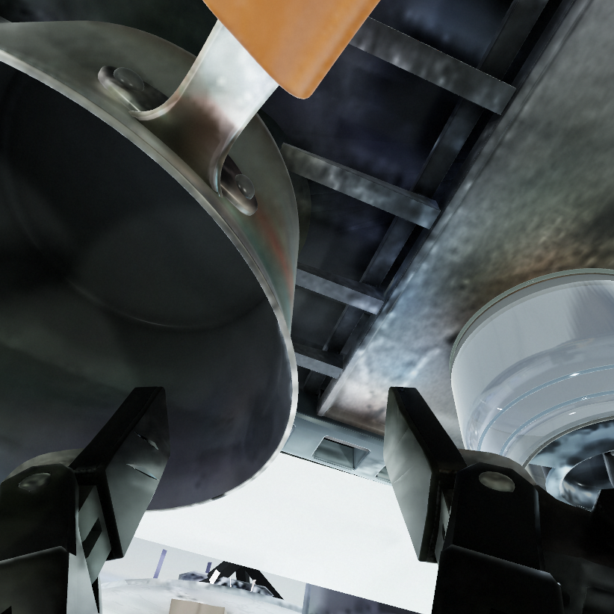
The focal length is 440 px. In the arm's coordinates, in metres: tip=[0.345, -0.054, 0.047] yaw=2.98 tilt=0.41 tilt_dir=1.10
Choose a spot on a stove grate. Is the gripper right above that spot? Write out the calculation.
Stove grate: at (506, 45)
Going straight down, the gripper lands at: (288, 358)
Gap right in the image ≈ 0.076 m
Gap up in the image ≈ 0.062 m
Image right, in the arm's axes = (cos(yaw), sin(yaw)) = (cos(2.98), sin(2.98)) = (-0.987, 0.161)
Image up, in the arm's axes = (-sin(yaw), cos(yaw)) = (-0.161, -0.987)
Move = gap right × image right + gap up × image up = 0.076 × (-0.987, 0.161) + 0.062 × (-0.161, -0.987) = (-0.085, -0.049) m
New position = tip + move = (0.345, -0.054) + (-0.085, -0.049) = (0.260, -0.103) m
Distance to move = √((-0.085)² + (-0.049)²) = 0.098 m
Lined up (within 0.02 m)? 0.098 ≥ 0.02, so no
